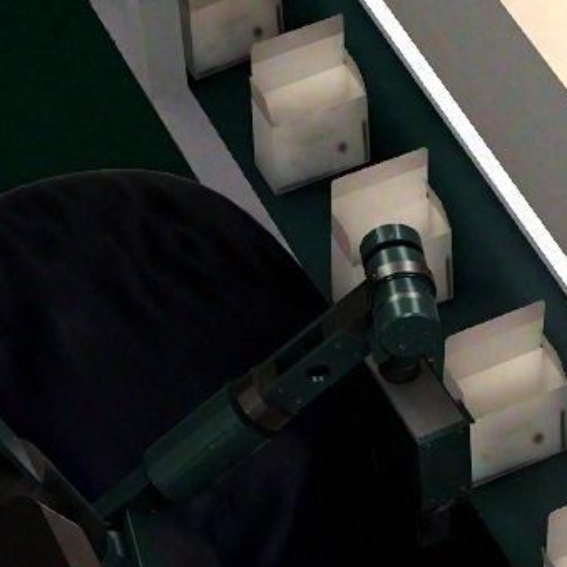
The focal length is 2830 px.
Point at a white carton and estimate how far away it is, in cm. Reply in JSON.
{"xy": [290, 79], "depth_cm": 275.3}
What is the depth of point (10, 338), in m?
2.490
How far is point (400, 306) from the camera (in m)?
2.011
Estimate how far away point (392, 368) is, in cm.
214.4
